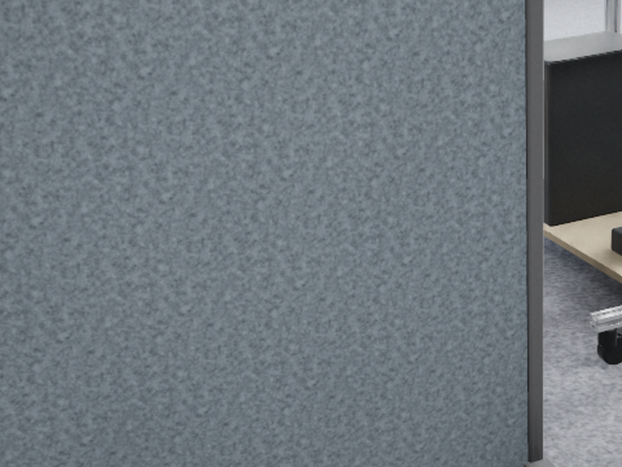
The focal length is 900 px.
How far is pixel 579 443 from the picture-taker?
1.04m

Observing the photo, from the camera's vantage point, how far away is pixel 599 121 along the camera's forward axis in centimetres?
137.7

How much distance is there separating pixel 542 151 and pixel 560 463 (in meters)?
0.37

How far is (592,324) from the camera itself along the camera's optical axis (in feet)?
3.82

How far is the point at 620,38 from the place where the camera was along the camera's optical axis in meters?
1.44

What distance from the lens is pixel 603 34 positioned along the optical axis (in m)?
1.48

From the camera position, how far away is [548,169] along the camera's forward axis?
1.38m

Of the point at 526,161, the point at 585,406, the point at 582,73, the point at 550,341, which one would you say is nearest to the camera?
the point at 526,161

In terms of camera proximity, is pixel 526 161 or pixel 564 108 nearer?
pixel 526 161

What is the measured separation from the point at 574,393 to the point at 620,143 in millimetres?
461

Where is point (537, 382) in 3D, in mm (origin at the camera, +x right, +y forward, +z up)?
(238, 946, -156)

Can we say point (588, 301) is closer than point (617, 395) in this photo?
No

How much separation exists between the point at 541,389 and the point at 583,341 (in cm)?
32.8

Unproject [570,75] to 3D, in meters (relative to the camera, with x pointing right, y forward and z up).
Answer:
(0.387, 1.337, 0.234)

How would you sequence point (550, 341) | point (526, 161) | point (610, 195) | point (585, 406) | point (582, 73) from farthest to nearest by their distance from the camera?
point (610, 195) > point (582, 73) > point (550, 341) > point (585, 406) > point (526, 161)

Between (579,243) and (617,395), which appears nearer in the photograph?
(617,395)

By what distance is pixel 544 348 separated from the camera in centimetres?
124.4

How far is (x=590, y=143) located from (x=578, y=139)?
0.02 meters

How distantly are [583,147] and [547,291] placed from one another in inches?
9.05

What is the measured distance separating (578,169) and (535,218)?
56.2 cm

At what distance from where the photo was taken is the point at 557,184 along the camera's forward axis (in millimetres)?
1392

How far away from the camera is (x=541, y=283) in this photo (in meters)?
0.90

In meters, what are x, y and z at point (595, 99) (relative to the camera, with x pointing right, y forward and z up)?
(0.432, 1.363, 0.204)
